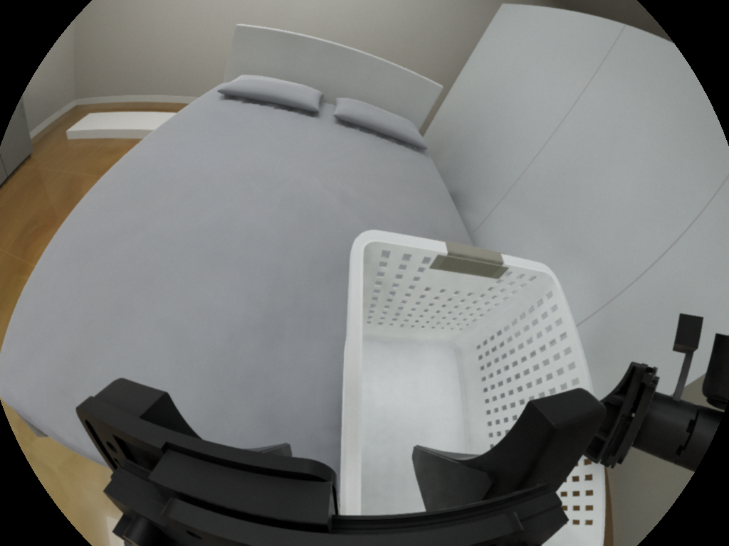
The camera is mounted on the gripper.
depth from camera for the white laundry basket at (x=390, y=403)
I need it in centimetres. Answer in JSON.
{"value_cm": 37.7}
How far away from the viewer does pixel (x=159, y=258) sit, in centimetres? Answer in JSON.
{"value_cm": 49.3}
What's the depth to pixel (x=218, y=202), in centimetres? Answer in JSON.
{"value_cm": 66.1}
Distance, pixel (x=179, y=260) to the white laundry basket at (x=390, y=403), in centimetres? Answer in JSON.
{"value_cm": 54.0}
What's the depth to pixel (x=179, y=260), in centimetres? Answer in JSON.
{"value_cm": 51.4}
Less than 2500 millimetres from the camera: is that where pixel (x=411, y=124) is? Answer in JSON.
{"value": true}
